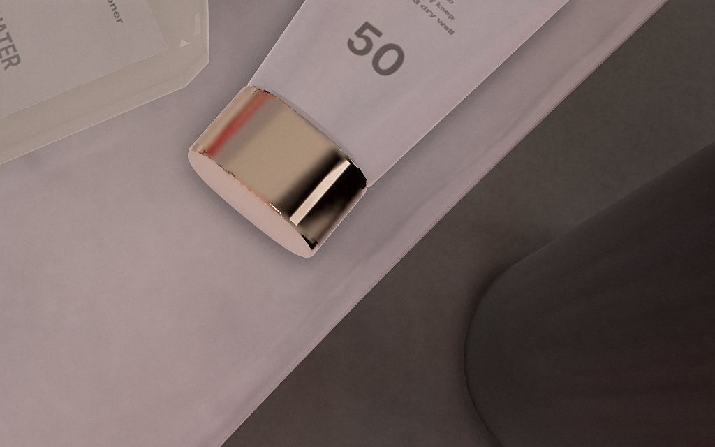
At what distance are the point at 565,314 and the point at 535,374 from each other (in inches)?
2.77

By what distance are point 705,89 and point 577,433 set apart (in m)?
0.327

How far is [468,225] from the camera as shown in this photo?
0.800 m

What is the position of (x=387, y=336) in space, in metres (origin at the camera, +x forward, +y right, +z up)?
(0.788, 0.017, -0.064)

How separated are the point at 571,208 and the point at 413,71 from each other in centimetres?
51.8

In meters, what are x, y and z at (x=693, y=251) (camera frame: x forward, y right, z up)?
(0.376, 0.090, -0.008)

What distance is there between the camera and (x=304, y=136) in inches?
11.51

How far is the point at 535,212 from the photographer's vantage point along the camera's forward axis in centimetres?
80.4

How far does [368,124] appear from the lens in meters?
0.297

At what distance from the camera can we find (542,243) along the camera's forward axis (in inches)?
31.57

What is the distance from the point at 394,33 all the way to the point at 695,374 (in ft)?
0.469

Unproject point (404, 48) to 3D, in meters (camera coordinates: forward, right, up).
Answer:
(0.301, 0.010, 0.038)

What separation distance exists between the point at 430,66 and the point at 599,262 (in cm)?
20.4

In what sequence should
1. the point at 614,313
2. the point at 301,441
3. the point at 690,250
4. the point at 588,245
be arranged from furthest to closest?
the point at 301,441
the point at 588,245
the point at 614,313
the point at 690,250

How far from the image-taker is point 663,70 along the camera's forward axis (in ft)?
2.695

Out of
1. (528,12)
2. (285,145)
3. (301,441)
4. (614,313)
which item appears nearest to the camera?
(285,145)

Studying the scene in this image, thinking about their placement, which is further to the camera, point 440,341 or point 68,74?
point 440,341

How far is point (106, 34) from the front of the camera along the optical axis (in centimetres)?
29.5

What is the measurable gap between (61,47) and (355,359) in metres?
0.508

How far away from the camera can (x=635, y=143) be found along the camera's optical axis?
814 mm

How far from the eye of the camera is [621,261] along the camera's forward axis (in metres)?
0.456

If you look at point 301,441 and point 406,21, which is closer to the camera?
point 406,21
